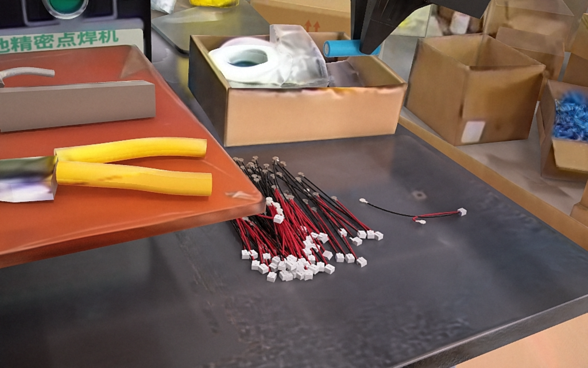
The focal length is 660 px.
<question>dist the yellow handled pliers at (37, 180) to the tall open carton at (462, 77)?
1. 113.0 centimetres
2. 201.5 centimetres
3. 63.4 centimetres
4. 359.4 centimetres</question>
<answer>2</answer>
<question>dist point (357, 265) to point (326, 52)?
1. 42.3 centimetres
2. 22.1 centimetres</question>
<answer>2</answer>
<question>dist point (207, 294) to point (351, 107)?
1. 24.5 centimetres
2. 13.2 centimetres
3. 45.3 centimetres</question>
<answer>1</answer>
